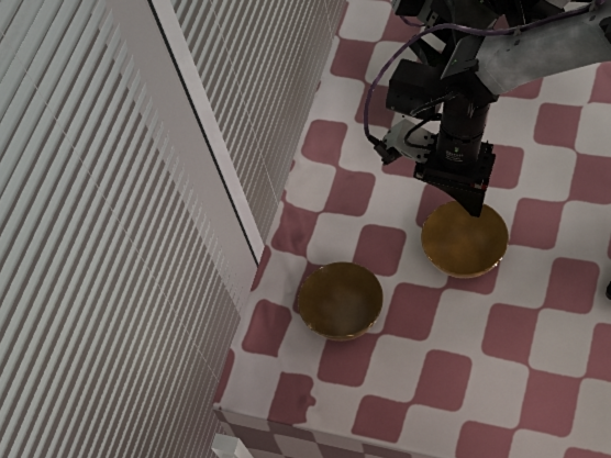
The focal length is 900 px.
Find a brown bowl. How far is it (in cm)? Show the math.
Location: (451, 238)
Edges: (421, 239), (508, 239)
Apparent span = 508 - 421 = 87 px
Actual span ≈ 12.0 cm
Depth = focal length · actual span / apparent span = 900 · 12.0 / 87 = 124.1 cm
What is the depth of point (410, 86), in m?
1.137
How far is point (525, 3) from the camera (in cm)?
138.8
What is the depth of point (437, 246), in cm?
130.0
